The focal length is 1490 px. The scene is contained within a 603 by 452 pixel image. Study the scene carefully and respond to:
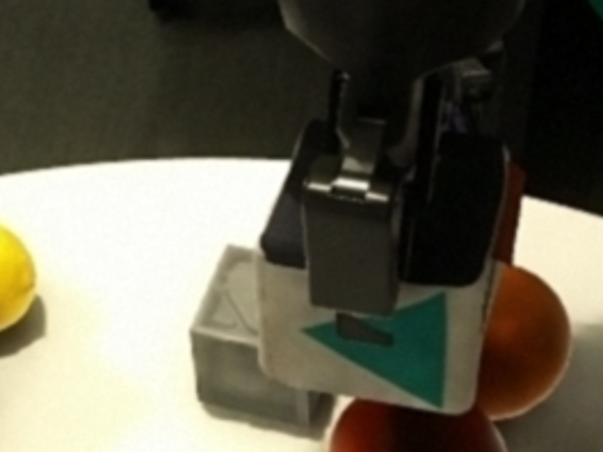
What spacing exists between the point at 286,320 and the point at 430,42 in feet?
0.454

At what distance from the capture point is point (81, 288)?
743 millimetres

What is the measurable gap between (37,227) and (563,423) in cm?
28.5

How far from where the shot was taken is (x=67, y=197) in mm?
786

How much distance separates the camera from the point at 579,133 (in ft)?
3.636

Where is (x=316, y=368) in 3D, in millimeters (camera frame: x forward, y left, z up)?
(541, -5, -52)

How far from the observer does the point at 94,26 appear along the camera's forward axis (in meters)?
2.020

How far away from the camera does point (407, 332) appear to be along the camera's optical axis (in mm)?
512

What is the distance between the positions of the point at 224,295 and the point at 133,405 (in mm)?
73

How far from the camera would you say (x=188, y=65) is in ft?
6.441

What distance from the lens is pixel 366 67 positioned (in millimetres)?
435

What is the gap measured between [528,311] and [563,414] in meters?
0.071

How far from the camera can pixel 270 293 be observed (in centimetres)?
52.1

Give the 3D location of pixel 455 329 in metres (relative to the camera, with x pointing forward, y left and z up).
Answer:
(0.509, -0.052, -0.035)

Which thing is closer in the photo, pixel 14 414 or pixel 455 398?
pixel 455 398

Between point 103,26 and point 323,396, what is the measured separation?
1396 mm

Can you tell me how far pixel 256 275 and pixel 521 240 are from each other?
27.3cm

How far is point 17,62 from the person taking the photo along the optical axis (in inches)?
77.66

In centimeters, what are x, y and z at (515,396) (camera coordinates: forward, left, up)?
(64.7, -9.1, -7.3)
